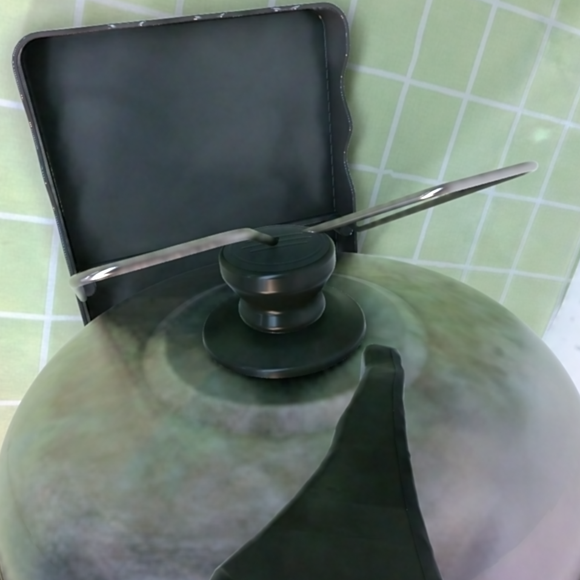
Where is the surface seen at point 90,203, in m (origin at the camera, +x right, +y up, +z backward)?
(-0.090, 0.039, -0.271)

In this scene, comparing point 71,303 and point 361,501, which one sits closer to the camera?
point 361,501

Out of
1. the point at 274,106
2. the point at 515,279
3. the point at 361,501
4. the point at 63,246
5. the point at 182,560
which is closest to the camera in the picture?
the point at 361,501

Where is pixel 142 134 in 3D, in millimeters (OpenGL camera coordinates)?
(-65, 69, -267)

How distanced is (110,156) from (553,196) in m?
0.266

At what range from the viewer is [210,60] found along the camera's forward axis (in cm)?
26.5

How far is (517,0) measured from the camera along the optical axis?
0.312 meters

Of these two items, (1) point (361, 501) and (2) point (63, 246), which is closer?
(1) point (361, 501)

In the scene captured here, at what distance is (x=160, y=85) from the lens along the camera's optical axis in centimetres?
26.2

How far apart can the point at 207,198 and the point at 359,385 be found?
0.208 metres

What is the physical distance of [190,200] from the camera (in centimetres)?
28.7

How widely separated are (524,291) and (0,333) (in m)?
0.313

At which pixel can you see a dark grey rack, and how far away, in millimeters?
(139,112), 263 millimeters

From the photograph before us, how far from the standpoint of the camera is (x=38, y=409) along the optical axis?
0.634ft

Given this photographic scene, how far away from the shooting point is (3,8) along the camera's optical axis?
23.3 cm

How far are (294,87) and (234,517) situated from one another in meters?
0.205

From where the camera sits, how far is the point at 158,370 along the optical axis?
190mm

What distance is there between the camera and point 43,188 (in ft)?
0.864
